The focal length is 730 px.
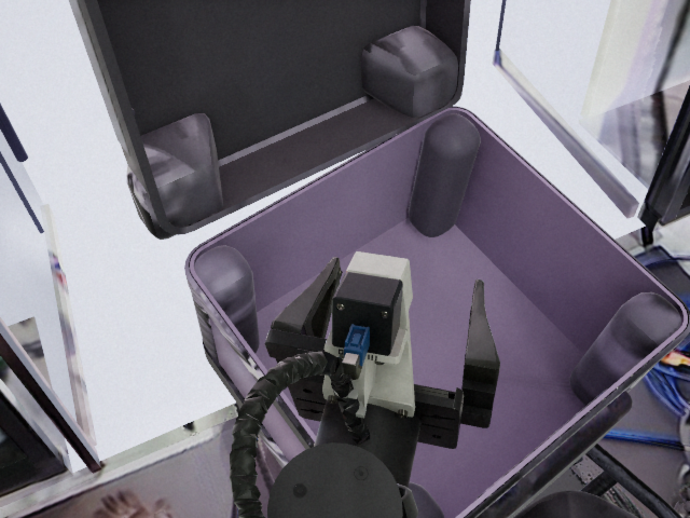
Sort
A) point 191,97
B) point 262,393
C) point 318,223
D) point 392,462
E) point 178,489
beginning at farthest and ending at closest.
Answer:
point 178,489 → point 318,223 → point 191,97 → point 392,462 → point 262,393

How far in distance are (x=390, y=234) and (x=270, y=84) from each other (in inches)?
11.95

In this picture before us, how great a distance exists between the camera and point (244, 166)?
0.804 meters

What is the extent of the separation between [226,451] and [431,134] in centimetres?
120.3

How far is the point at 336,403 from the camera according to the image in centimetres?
41.3

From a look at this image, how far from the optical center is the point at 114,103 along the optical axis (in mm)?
628

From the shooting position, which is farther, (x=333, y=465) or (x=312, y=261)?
(x=312, y=261)

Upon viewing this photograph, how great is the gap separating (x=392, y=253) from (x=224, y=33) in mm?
390

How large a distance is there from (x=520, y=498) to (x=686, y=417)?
1.366 m

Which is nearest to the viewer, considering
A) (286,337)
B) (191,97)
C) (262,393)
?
(262,393)

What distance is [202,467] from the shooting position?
1788 millimetres

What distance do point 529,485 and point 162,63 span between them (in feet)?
1.696

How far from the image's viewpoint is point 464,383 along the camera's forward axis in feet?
1.391

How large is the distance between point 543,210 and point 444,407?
0.496m

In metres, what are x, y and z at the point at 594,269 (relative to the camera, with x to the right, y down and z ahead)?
(0.278, 0.011, 0.816)

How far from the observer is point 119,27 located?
2.123 ft

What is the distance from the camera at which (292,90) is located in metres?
0.807

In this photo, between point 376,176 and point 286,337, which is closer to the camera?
point 286,337

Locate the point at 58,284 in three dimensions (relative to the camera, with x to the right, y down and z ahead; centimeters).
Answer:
(-81.5, 7.2, 208.4)

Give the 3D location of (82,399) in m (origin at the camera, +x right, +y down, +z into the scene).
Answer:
(-0.662, 0.355, 1.847)

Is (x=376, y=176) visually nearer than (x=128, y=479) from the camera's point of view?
Yes

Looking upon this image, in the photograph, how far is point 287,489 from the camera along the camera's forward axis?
1.018 feet

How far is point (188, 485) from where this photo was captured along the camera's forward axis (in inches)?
69.37
